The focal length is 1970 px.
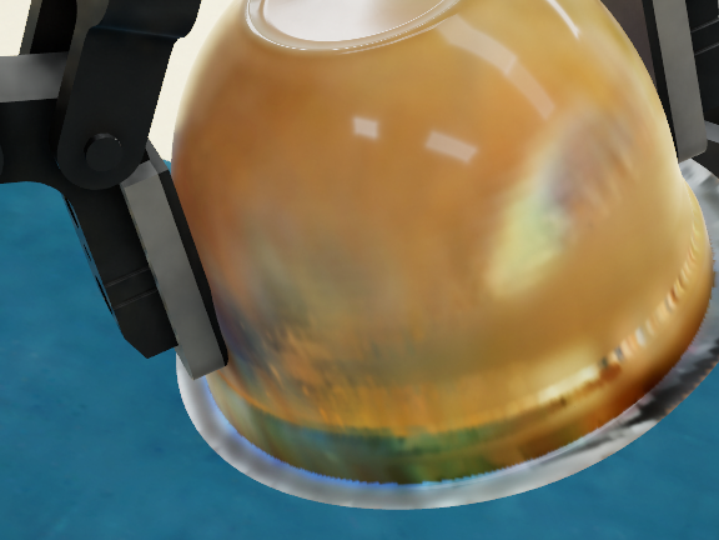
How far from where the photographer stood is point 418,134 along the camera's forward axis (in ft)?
0.839

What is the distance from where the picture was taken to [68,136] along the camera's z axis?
25.7 centimetres

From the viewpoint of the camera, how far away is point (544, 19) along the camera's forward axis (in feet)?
0.870

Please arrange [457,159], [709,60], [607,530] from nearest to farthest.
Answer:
[457,159] → [709,60] → [607,530]

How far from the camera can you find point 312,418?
27.8cm

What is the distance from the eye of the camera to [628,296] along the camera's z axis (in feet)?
0.897

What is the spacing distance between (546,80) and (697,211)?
0.047 m

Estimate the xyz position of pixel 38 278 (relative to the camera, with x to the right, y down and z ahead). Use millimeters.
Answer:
(-80, 2, 491)

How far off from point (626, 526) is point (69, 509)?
125 millimetres

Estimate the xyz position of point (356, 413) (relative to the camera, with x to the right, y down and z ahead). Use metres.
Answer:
(0.000, 0.020, 0.273)

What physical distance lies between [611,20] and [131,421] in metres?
0.207

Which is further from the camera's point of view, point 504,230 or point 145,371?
point 145,371

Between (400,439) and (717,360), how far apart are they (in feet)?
0.155

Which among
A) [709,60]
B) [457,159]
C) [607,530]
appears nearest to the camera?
[457,159]

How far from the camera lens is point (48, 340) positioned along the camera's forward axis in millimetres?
472

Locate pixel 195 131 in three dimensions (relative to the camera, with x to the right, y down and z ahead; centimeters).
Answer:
(-2.3, -1.9, 27.4)

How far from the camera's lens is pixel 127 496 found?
17.08 inches

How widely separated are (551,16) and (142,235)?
0.063 m

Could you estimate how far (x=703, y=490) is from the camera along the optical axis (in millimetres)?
461

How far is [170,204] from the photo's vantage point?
0.269m

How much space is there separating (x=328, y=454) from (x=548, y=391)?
0.033 metres

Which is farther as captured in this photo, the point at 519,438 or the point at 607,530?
the point at 607,530

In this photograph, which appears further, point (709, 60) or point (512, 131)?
point (709, 60)
